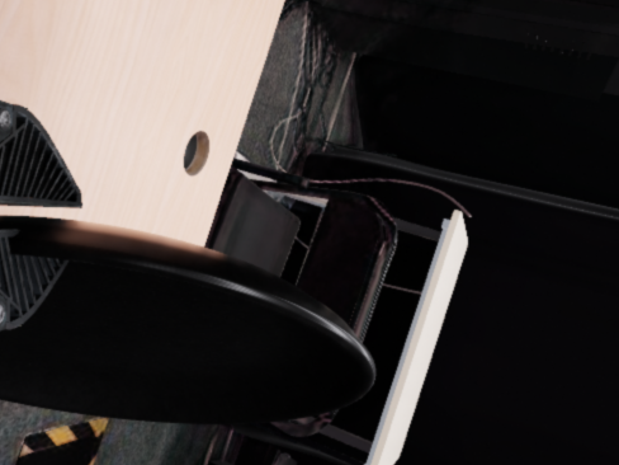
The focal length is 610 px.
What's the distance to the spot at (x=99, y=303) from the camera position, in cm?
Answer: 22.8 cm
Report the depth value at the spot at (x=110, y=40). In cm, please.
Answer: 48.3 cm
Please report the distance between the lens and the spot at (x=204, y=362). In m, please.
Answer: 0.289 m
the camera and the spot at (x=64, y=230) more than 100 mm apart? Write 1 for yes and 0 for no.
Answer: 1
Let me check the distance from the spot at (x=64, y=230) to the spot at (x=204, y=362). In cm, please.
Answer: 14.8 cm
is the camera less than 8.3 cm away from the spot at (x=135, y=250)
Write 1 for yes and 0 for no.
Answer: 0
